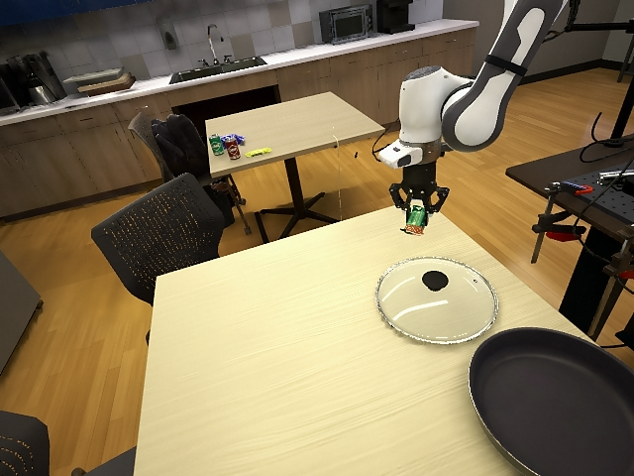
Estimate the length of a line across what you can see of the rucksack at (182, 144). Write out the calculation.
True span: about 25.4 cm
Edge pixels: (162, 155), (199, 136)
Span in pixels = sqrt((199 - 162)^2 + (155 - 136)^2) = 42 px
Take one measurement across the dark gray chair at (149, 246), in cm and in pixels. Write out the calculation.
True span: about 43.3 cm
Edge pixels: (115, 272), (212, 201)
Span in pixels = sqrt((212 - 115)^2 + (272 - 201)^2) = 120 px
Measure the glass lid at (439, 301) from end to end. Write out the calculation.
True span: about 27.4 cm
Edge pixels: (376, 301), (498, 301)
Span in pixels = 498 - 376 = 122 px
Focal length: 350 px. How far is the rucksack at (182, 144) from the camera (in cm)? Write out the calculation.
Depth = focal length * true span / span in pixels = 350 * 25.4 / 42 = 211.7 cm
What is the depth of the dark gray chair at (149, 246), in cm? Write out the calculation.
Depth = focal length * true span / span in pixels = 350 * 43.3 / 120 = 126.3 cm
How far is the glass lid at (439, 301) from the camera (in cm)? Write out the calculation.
Depth = focal length * true span / span in pixels = 350 * 27.4 / 122 = 78.6 cm
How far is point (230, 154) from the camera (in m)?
1.711
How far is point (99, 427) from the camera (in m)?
1.431
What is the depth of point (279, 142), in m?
1.846
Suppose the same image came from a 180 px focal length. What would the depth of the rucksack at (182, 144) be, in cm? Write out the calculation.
Depth = focal length * true span / span in pixels = 180 * 25.4 / 42 = 108.9 cm
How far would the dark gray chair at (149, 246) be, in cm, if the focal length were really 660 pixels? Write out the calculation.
Depth = focal length * true span / span in pixels = 660 * 43.3 / 120 = 238.1 cm
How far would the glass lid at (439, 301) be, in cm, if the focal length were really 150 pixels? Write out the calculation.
Depth = focal length * true span / span in pixels = 150 * 27.4 / 122 = 33.7 cm
